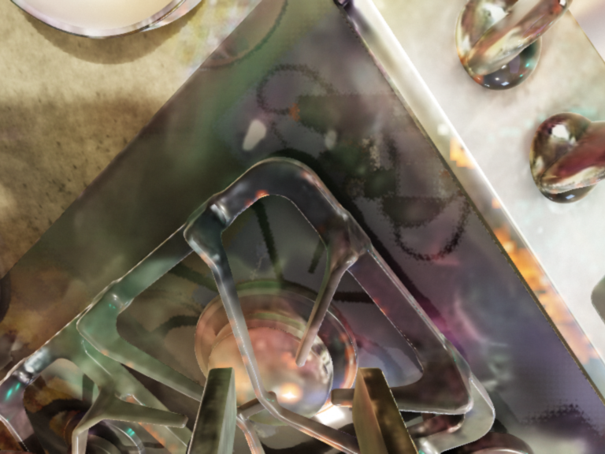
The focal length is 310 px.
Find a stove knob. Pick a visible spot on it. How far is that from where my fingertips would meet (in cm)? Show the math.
Where the fingertips would meet: pixel (294, 386), depth ~ 9.6 cm
Stove knob: pixel (569, 143), depth ~ 16.6 cm
Forward = object depth - fingertip depth = 16.6 - 9.6 = 7.0 cm
Right of the fingertips ~ 15.0 cm
Down from the fingertips ~ -9.3 cm
Straight-line distance = sqrt(forward**2 + right**2 + down**2) = sqrt(7.0**2 + 15.0**2 + (-9.3)**2) = 19.0 cm
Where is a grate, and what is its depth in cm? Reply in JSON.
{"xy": [453, 396], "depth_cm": 16.7}
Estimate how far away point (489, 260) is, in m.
0.189
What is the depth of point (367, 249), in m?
0.168
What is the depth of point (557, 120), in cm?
17.0
